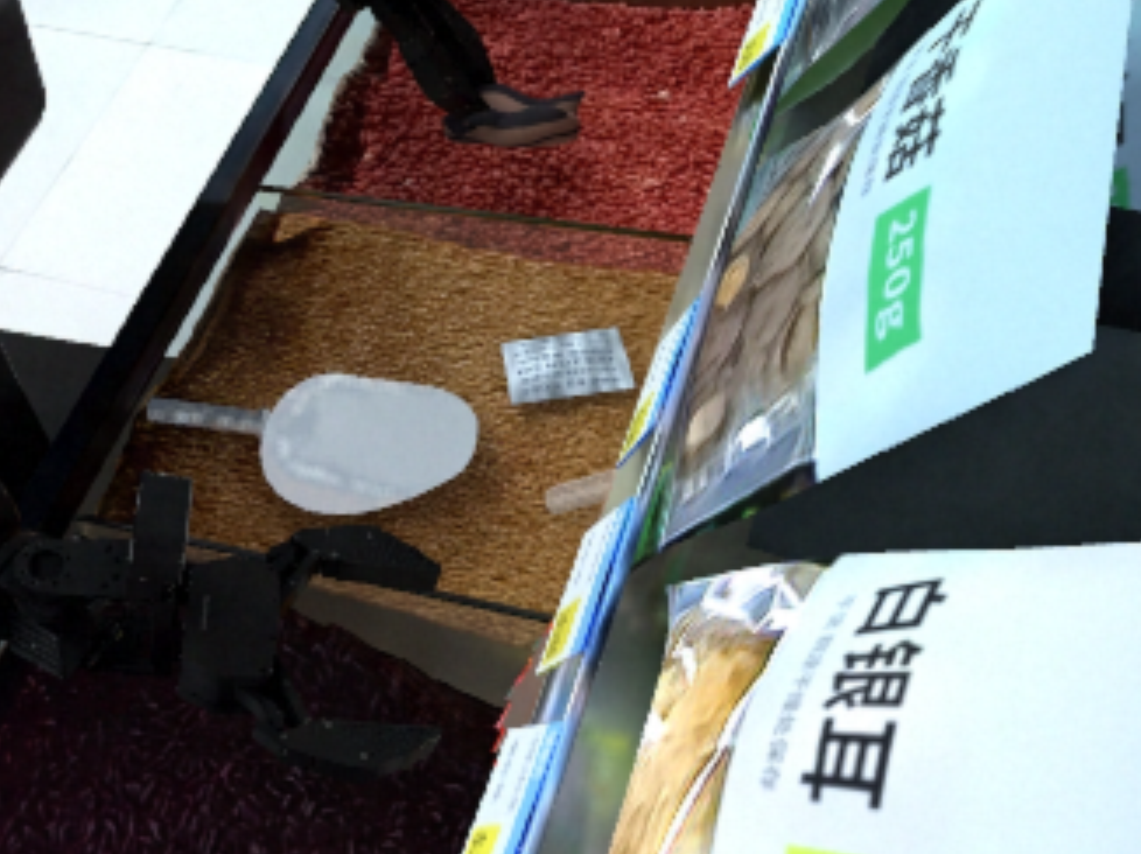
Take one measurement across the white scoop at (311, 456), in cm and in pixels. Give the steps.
True span ≈ 10.8 cm
Opposite edges: (311, 378), (311, 510)
Span in the image = 510 - 378 = 132 px
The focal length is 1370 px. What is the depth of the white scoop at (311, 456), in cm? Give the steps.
Depth = focal length × true span / span in the image = 1370 × 10.8 / 132 = 112.1 cm
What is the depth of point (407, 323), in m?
1.19
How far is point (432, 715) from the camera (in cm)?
108.0
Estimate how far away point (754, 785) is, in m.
0.38
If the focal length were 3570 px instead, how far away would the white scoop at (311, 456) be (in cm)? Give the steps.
Depth = focal length × true span / span in the image = 3570 × 10.8 / 132 = 292.1 cm
